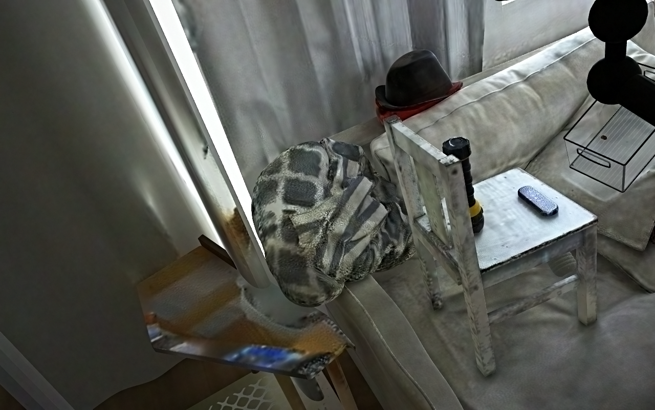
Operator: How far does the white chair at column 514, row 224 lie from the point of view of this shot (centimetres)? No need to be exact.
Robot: 108
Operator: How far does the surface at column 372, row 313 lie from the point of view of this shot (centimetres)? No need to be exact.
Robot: 111
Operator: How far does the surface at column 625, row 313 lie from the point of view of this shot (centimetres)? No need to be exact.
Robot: 113
